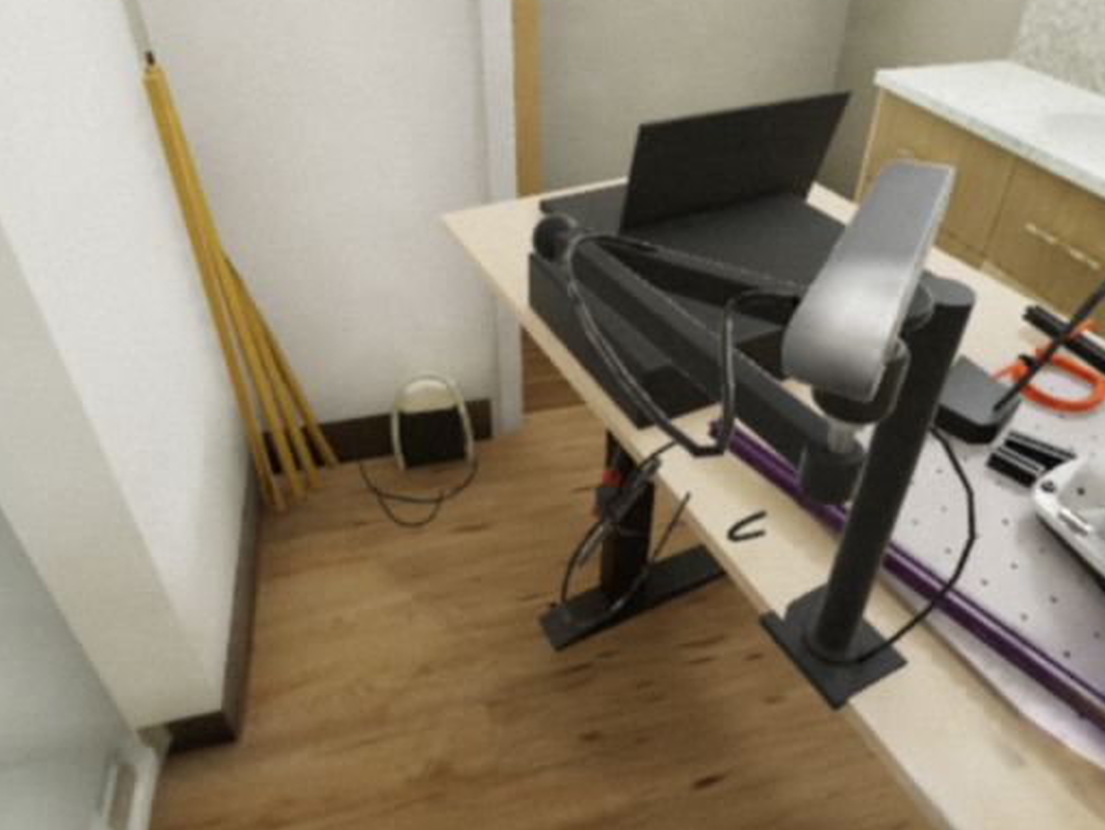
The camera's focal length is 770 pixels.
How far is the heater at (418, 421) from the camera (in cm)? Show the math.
Physical size ≈ 18.3 cm
Edge pixels: (392, 426), (467, 414)
Apparent size = √((467 - 392)² + (426 - 414)²) = 76 px
Distance = focal length × physical size / apparent size = 770 × 18.3 / 76 = 185.4 cm
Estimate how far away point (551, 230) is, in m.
0.591
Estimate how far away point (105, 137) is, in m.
1.158
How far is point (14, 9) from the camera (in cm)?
90.6
